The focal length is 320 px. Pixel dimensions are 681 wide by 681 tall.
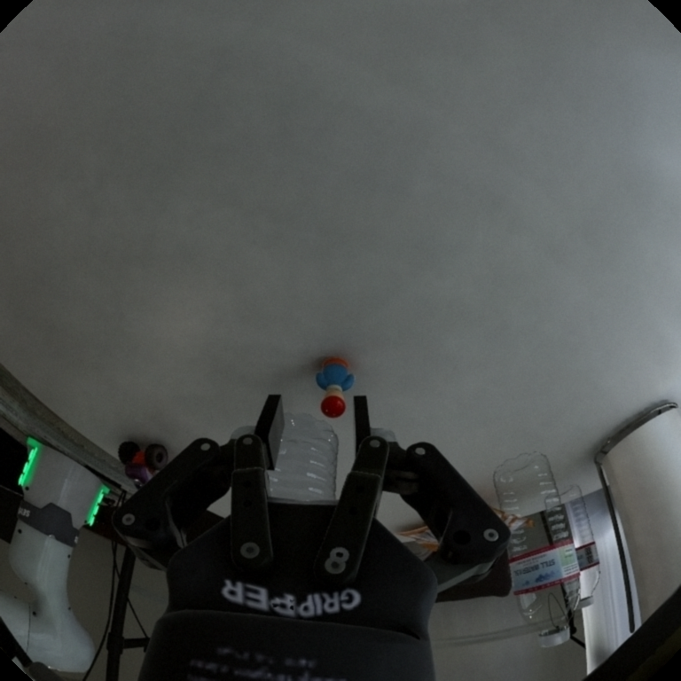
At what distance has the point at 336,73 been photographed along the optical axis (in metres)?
0.082

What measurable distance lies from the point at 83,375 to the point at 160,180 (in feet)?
0.643

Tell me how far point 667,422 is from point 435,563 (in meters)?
0.331

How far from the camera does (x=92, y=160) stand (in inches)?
3.79

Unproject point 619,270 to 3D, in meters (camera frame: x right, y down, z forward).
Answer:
(0.156, -0.039, 0.125)

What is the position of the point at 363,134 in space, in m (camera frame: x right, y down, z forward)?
(0.008, -0.075, 0.098)

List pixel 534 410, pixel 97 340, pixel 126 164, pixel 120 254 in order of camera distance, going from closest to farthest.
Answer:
1. pixel 126 164
2. pixel 120 254
3. pixel 97 340
4. pixel 534 410

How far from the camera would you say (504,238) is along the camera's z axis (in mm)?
123

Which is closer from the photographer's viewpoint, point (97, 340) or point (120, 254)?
point (120, 254)

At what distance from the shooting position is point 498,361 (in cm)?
17.6

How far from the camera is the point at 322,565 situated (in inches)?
2.80

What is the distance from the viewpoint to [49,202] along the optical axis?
0.348 ft

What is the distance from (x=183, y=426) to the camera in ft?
0.797

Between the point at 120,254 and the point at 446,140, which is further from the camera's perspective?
the point at 120,254

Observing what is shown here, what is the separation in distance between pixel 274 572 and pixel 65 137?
0.196m

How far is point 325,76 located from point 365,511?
14.6 cm

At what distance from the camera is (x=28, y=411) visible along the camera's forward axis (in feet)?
0.998
